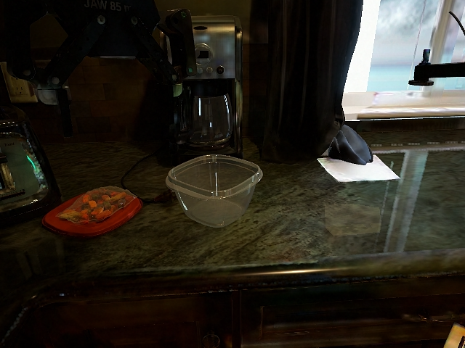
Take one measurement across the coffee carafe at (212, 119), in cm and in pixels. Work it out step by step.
Real size ≈ 11.0 cm
Edges: (192, 119), (232, 119)
Size in the image = 232 − 192 = 40 px
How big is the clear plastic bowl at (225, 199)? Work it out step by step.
Real size ≈ 16.0 cm
Edges: (173, 168), (249, 203)
Size in the image = √((249 − 173)² + (203 − 168)²) = 84 px
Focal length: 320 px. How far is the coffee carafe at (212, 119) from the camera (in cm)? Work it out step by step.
Depth = focal length × real size / size in the image = 320 × 11.0 / 40 = 88.0 cm
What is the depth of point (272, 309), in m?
0.558
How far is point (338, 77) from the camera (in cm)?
93.1
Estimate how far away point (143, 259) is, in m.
0.513
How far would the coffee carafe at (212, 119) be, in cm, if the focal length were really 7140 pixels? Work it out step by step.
Depth = focal length × real size / size in the image = 7140 × 11.0 / 40 = 1963.5 cm
